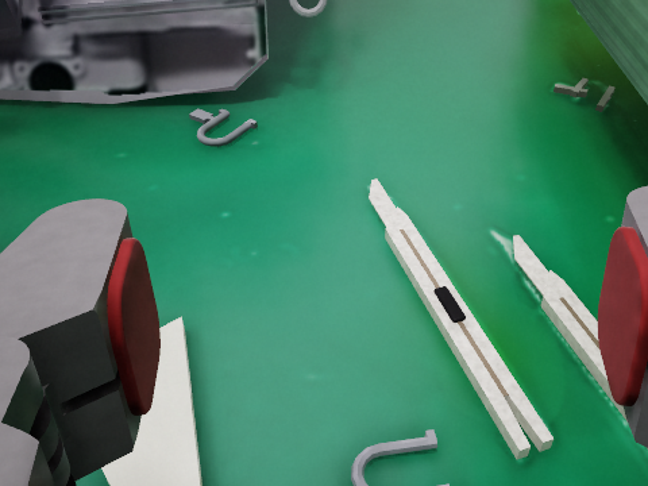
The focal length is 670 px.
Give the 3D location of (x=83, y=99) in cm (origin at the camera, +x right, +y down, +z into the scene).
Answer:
(-14.9, -8.9, 42.5)

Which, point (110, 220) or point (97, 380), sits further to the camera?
point (110, 220)

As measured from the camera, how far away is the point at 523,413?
245 millimetres

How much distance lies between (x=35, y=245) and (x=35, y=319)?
27mm

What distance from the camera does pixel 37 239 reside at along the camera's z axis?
0.137 m

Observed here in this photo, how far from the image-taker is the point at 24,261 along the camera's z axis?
0.427ft

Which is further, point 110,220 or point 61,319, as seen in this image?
point 110,220

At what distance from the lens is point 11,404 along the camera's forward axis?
95 mm

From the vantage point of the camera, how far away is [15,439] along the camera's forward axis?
88mm

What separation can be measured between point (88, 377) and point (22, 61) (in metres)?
0.361

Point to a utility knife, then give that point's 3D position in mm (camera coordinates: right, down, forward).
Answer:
[413, 253], at (42, 5, 312)

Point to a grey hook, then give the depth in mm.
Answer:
(398, 448), 239 mm

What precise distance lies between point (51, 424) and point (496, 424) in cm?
18.1

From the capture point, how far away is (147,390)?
137 millimetres

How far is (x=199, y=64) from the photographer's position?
415 mm

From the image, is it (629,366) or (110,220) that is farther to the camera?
(110,220)

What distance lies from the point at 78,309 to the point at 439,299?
0.640ft

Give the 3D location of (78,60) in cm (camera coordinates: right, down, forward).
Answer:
(-15.0, -11.2, 41.9)

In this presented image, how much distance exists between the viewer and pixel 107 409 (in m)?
0.125
